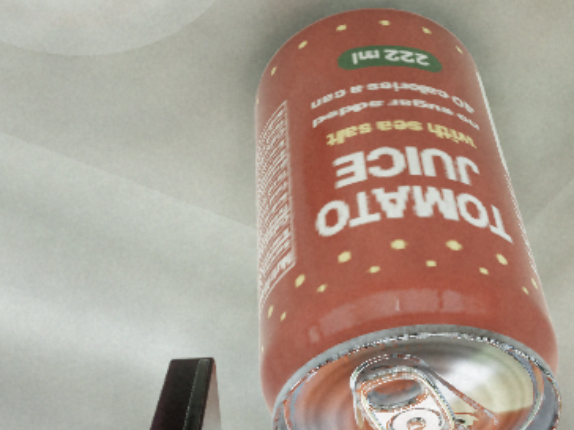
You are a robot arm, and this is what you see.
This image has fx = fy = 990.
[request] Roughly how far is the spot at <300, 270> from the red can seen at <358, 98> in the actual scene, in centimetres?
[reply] 4.4
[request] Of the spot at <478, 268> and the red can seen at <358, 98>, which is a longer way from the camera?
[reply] red can seen at <358, 98>
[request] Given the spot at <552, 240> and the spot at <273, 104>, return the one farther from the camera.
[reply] spot at <552, 240>
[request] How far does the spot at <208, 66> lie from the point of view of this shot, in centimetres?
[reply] 25.1
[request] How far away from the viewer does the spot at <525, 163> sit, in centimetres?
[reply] 27.4
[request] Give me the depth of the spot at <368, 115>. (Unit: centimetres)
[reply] 20.3
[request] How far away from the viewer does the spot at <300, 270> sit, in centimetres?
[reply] 18.3
